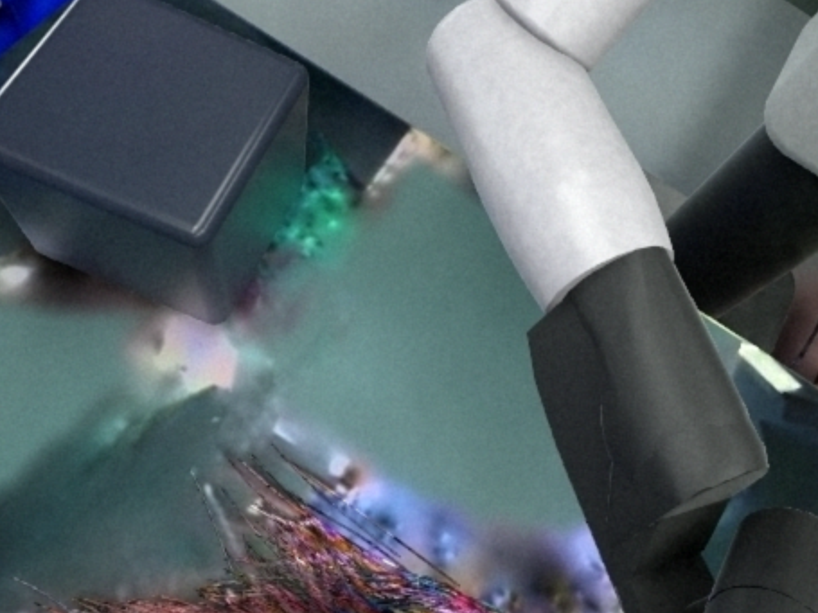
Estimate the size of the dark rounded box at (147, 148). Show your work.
Actual size ≈ 22.2 cm
Opposite edges: (4, 84), (289, 211)
Size in pixels = √((289 - 4)² + (211 - 84)²) = 312 px
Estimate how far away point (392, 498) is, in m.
0.66
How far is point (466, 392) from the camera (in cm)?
70.7
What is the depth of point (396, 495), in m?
0.66
